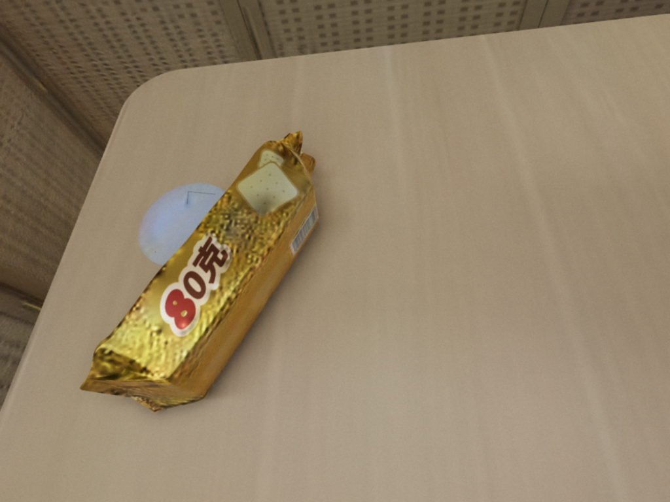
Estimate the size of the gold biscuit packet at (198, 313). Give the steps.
Actual size ≈ 16.4 cm
Endpoints: (130, 397), (312, 174)
Size in the image = √((312 − 130)² + (397 − 174)²) = 288 px
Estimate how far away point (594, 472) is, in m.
0.19
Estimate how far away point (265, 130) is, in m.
0.34
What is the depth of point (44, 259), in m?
0.66
